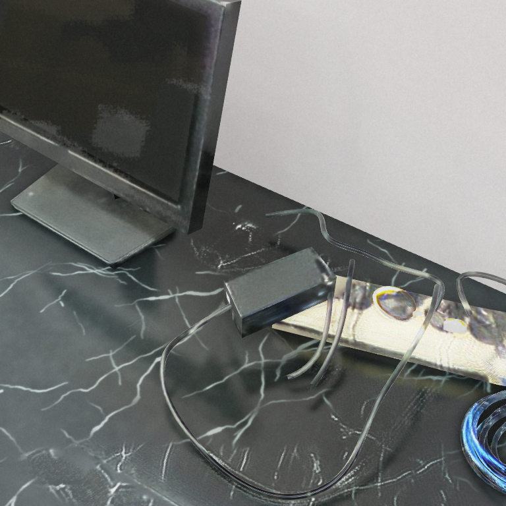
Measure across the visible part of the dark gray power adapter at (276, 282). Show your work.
True span ≈ 5.7 cm
Edges: (268, 263), (292, 316)
Apparent span = √((292 - 268)² + (316 - 263)²) = 58 px
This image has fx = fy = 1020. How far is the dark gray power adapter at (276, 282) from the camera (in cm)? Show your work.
Depth = focal length × true span / apparent span = 1020 × 5.7 / 58 = 100.2 cm
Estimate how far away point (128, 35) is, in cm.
93.7
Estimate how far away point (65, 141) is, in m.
1.033
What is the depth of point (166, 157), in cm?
95.8
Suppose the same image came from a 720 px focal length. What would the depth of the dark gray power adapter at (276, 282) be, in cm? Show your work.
Depth = focal length × true span / apparent span = 720 × 5.7 / 58 = 70.8 cm
